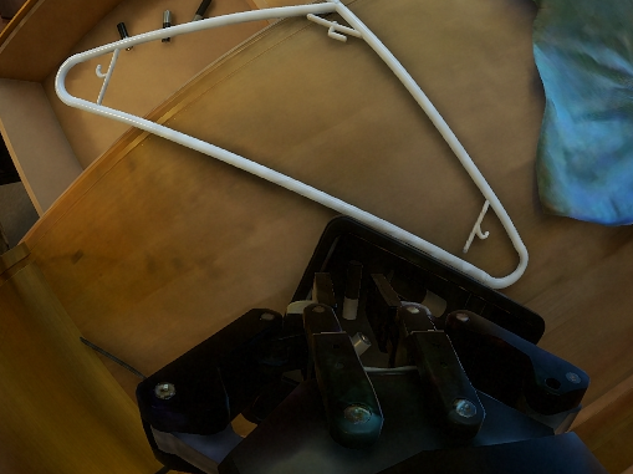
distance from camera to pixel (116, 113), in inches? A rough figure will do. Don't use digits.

nine inches

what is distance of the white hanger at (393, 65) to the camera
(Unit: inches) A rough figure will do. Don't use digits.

nine inches

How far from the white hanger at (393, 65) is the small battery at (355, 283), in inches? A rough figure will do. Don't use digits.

six inches

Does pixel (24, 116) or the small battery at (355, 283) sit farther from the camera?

pixel (24, 116)

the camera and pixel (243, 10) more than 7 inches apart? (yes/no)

yes

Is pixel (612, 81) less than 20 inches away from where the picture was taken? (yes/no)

yes

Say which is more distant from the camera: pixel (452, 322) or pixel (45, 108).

pixel (45, 108)

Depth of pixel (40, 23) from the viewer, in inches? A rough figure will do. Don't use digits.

eleven inches

